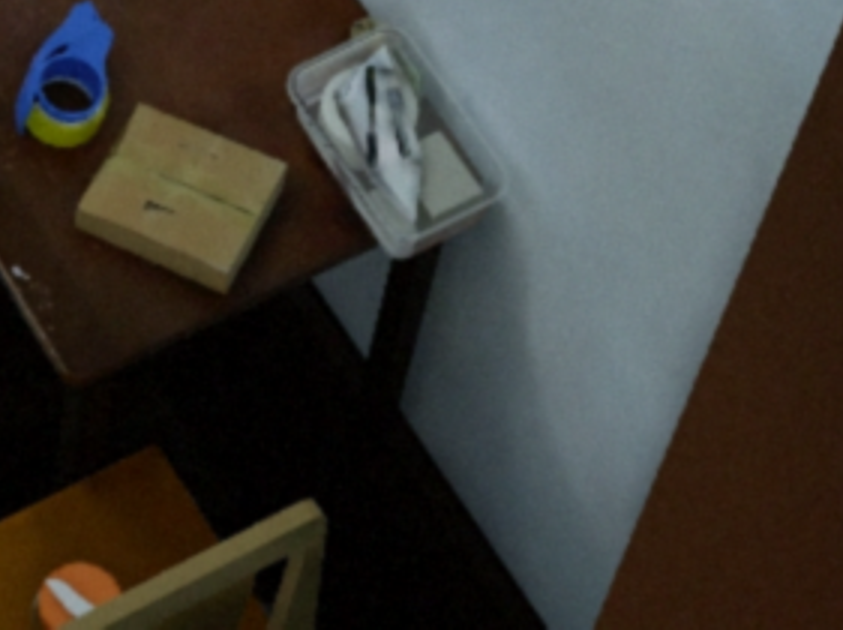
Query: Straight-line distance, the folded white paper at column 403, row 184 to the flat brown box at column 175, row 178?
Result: 26 centimeters
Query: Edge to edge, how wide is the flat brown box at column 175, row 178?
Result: 19 centimeters
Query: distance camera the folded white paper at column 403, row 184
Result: 430 centimeters
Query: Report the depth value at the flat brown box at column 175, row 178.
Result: 429 centimeters
